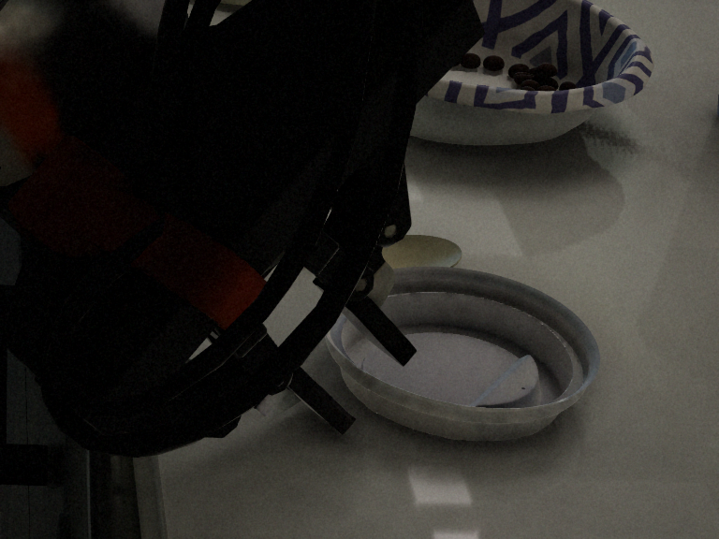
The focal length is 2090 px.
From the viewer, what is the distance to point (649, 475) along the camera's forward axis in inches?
26.45

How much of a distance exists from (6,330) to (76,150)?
46mm

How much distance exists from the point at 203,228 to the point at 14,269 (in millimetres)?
1499

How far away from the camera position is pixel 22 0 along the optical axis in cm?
48.2

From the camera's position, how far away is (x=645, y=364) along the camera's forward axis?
73.7cm

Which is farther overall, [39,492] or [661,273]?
[39,492]

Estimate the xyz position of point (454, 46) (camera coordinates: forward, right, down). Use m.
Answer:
(0.495, 0.023, -0.053)

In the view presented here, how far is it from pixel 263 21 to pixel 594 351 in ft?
0.803

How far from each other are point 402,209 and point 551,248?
0.190 meters

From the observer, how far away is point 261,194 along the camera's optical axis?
479 millimetres

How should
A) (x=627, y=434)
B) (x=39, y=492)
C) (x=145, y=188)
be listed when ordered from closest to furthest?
(x=145, y=188), (x=627, y=434), (x=39, y=492)

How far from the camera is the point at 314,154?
1.574ft

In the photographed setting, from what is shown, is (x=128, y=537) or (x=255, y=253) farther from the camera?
(x=128, y=537)

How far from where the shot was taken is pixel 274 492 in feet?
2.080

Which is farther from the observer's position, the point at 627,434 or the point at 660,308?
the point at 660,308

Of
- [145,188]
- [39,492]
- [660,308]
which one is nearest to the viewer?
[145,188]

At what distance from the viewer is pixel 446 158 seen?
2.863 ft

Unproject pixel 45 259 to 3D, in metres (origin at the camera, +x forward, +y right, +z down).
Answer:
(0.491, -0.074, -0.002)

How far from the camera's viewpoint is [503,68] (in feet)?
3.157

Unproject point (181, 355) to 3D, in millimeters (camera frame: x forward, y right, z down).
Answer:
(489, -42, 20)

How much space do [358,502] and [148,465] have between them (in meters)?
0.070

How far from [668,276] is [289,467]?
8.55 inches

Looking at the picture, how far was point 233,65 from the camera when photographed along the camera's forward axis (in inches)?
19.40
